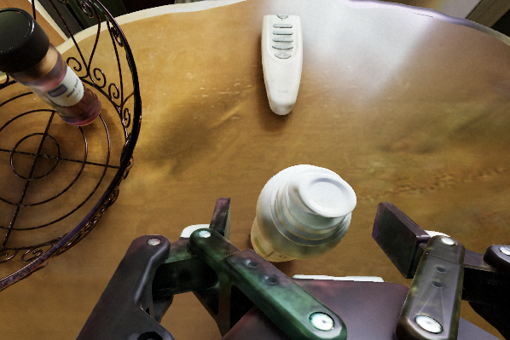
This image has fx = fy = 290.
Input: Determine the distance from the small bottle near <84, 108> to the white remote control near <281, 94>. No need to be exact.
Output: 22 cm
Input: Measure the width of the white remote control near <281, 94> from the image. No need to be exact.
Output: 5 cm
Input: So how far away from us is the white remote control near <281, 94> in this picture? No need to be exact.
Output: 34 cm
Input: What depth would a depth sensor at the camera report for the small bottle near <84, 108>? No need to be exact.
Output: 31 cm
